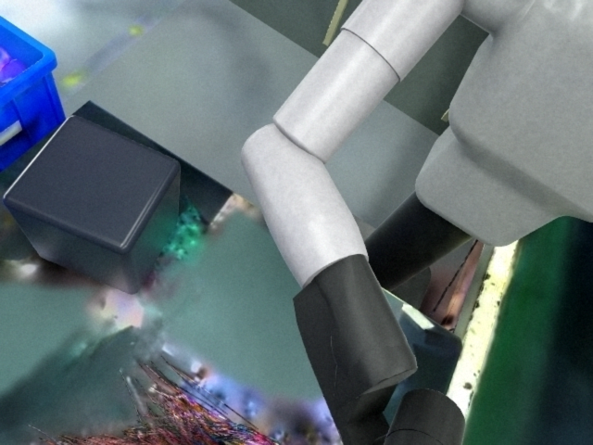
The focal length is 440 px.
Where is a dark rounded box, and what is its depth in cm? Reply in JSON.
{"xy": [87, 211], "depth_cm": 52.2}
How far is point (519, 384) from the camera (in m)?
0.787
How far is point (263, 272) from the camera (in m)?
0.750
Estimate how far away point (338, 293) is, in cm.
40.8
